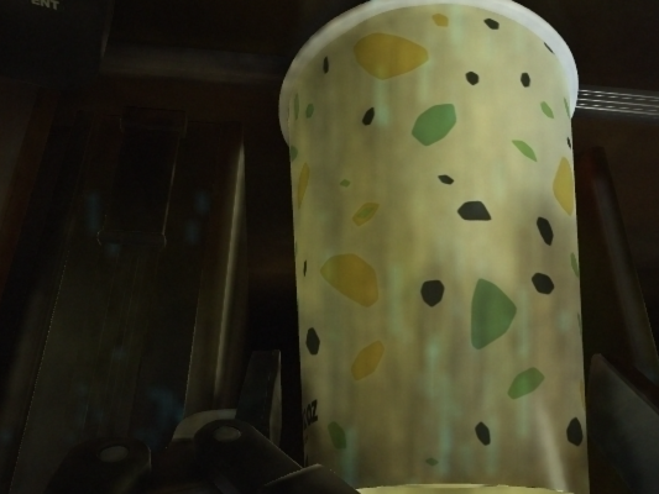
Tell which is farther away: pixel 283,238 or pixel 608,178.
Pixel 283,238.
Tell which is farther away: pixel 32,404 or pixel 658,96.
Pixel 658,96.
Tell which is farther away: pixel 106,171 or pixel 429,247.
Pixel 106,171.
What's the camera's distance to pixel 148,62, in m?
0.175 m.
